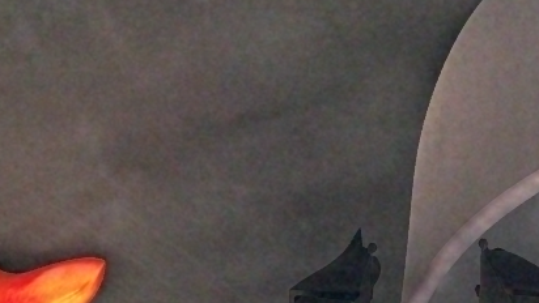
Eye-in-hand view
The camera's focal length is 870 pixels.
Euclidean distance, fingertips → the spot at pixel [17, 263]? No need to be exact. 0.19m.
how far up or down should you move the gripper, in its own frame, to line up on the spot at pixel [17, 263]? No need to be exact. Down: 0.05m.
